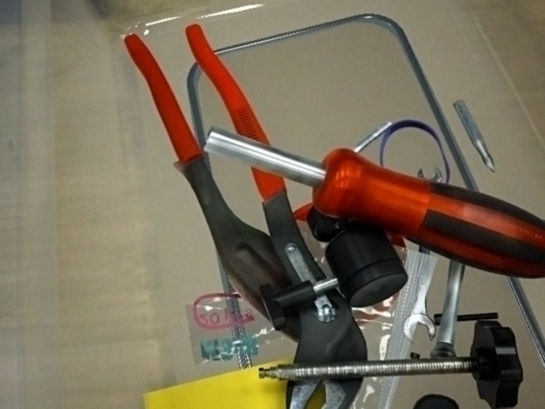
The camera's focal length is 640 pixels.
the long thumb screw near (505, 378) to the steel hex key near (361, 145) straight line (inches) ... 5
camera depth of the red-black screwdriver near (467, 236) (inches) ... 10
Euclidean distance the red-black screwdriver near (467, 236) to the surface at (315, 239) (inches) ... 3
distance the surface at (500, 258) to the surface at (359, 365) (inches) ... 3
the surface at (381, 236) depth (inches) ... 11
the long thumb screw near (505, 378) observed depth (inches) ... 9
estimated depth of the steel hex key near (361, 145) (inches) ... 13
